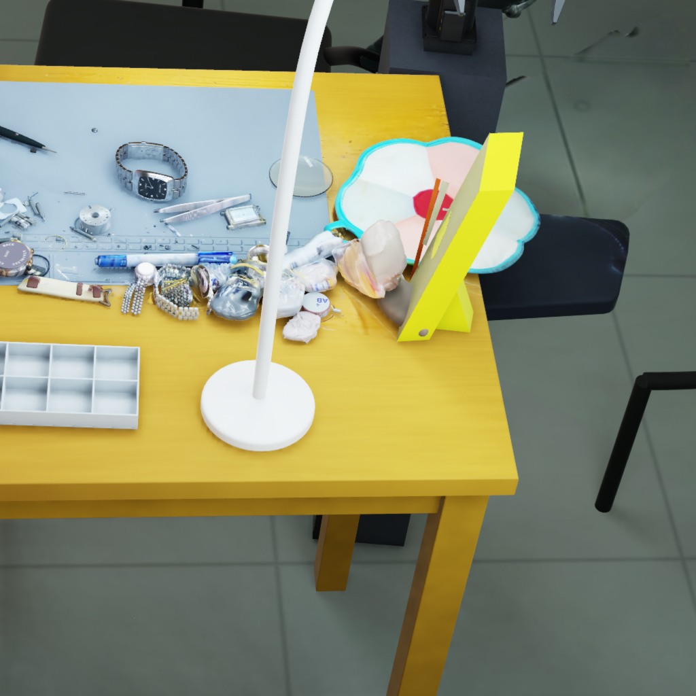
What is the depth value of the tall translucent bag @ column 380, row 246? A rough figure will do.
Approx. 185 centimeters.
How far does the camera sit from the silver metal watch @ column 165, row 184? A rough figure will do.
Approx. 200 centimeters.
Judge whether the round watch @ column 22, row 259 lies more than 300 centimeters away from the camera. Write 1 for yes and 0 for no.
0
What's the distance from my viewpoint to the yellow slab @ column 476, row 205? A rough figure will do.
Approx. 176 centimeters.
